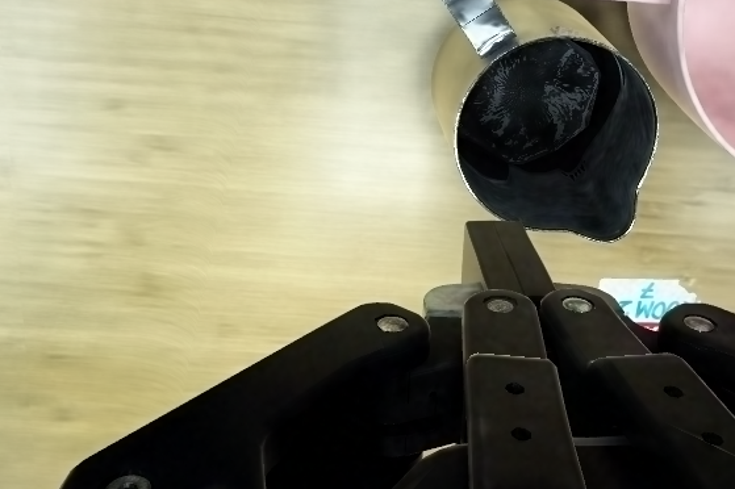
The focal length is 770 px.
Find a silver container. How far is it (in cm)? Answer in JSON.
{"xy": [523, 58], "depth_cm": 32.4}
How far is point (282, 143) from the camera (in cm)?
34.3
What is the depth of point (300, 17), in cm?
32.4
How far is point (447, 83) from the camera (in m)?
0.283
